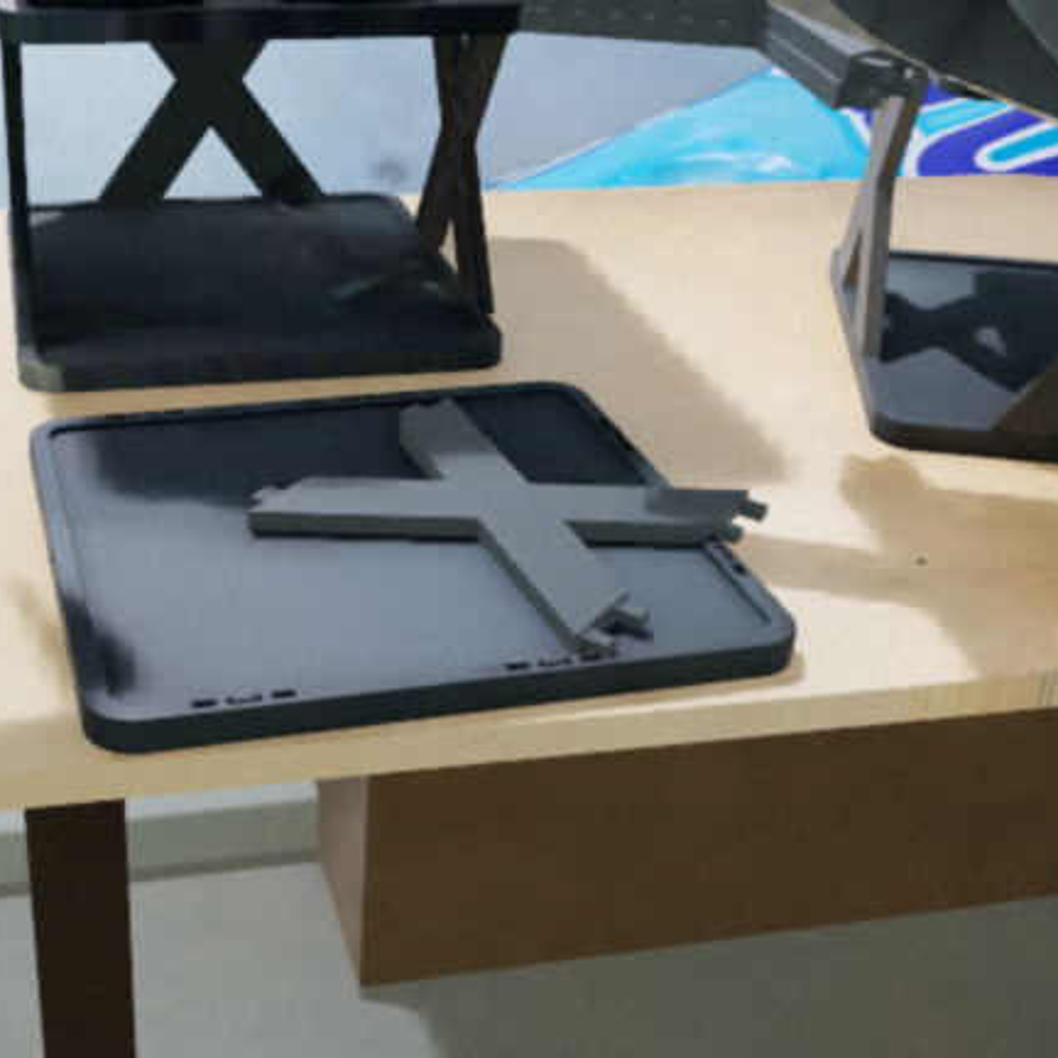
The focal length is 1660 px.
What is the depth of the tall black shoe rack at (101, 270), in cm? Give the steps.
Real size ≈ 24.6 cm
Edge pixels: (10, 197), (481, 197)
Apparent size = 481 - 10 = 471 px
Depth = focal length * real size / apparent size = 1660 * 24.6 / 471 = 86.7 cm
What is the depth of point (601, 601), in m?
0.615
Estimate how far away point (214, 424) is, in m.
0.765
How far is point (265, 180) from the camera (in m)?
1.060
